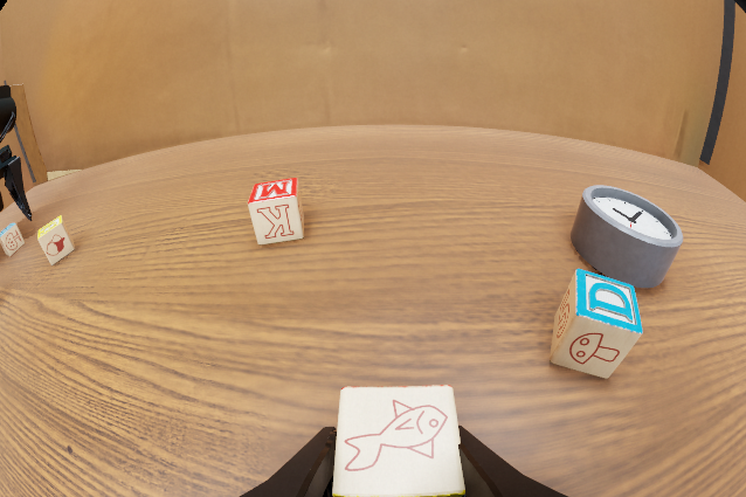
- From the wrist camera, does the block seen at [579, 326] show up left or right of the gripper?
= right
- What move in the plane at right angles to the fingers makes the tool tip face the clock seen at [605, 230] head-on in cm? Number only. Use signs: + is left and up.
= [-12, +6]
- How far ahead along the tool axis is the block seen at [579, 326] from the TCP in cm? Number only.
= 2
- After going 4 cm forward, am I still short of the clock seen at [605, 230]?
= Yes.
- Am I supposed to move up or down in my camera frame to point at the block seen at [579, 326]?
= up
